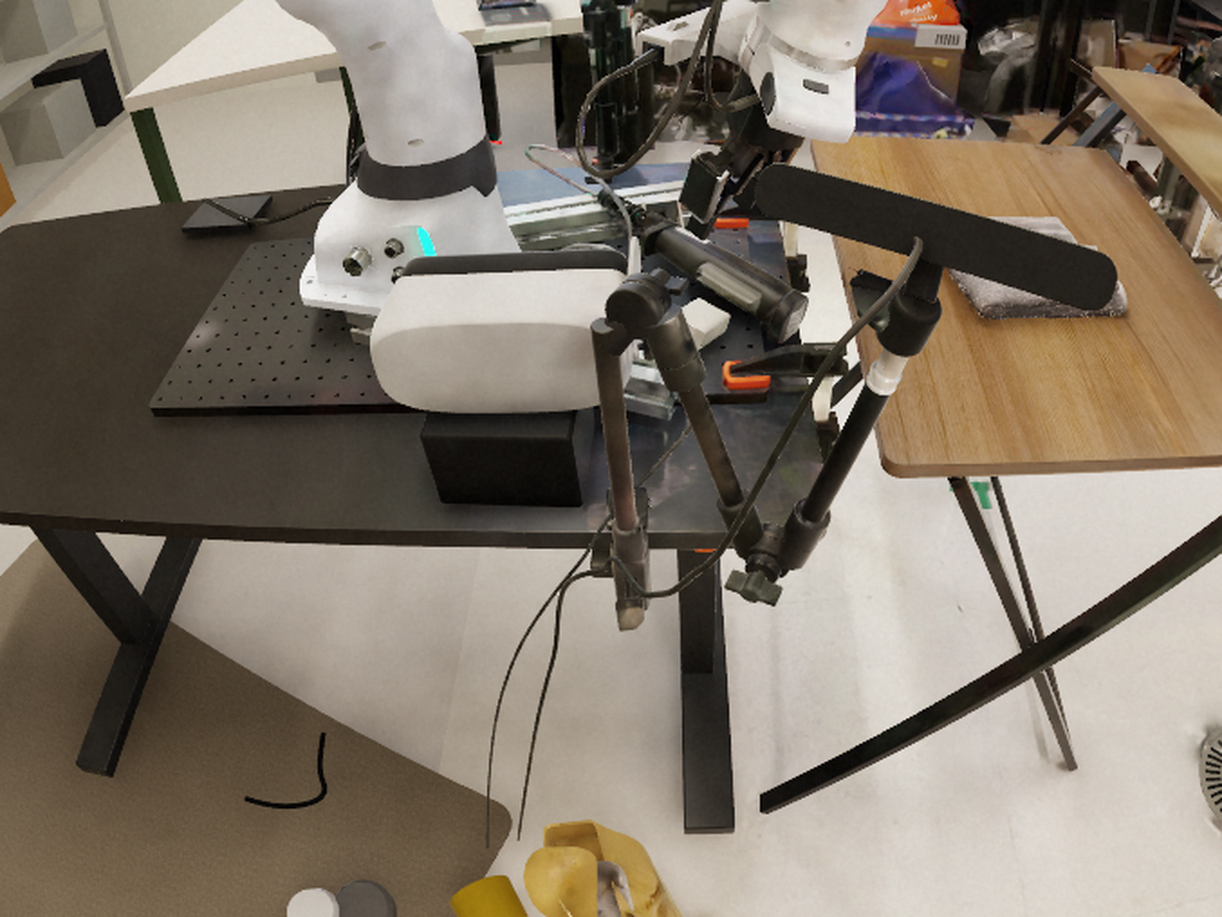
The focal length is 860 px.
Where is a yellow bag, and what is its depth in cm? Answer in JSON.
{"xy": [560, 879], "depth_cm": 84.1}
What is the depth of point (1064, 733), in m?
1.012
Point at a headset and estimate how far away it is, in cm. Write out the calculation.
Position in the image: (475, 351)
Edge pixels: (500, 253), (515, 413)
Span in pixels = √((515 - 500)² + (413 - 253)²) = 161 px
True span ≈ 11.8 cm
Distance from the camera = focal length × true span / span in pixels = 860 × 11.8 / 161 = 63.0 cm
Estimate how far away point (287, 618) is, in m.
1.397
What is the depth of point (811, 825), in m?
1.092
